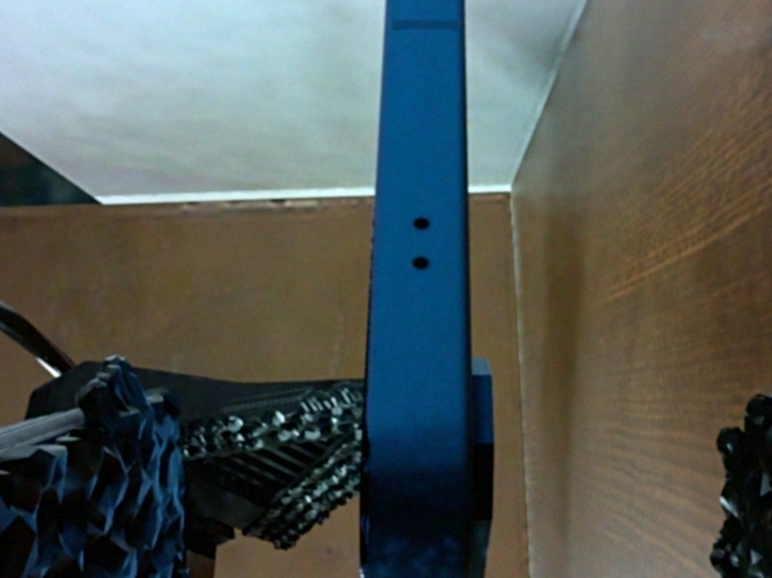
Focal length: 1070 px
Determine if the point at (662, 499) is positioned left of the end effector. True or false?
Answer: False
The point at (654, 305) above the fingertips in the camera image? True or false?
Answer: True.
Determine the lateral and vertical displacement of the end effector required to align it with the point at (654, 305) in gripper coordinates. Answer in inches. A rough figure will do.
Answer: The alignment correction needed for the point at (654, 305) in the gripper's frame is 3 in right and 4 in down.
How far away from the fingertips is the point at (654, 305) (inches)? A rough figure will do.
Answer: I'd put it at 12 in.
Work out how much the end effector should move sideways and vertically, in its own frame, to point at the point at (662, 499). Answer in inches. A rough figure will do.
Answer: To center the point at (662, 499) on the tool axis, the gripper moves 3 in right and 6 in down.
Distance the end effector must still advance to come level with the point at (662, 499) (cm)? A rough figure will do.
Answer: The point at (662, 499) is 25 cm ahead.
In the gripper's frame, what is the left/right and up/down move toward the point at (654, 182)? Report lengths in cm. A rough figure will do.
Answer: It's 8 cm right and 6 cm down in the gripper's frame.
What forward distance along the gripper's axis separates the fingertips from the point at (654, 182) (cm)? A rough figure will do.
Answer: Close to 29 cm.
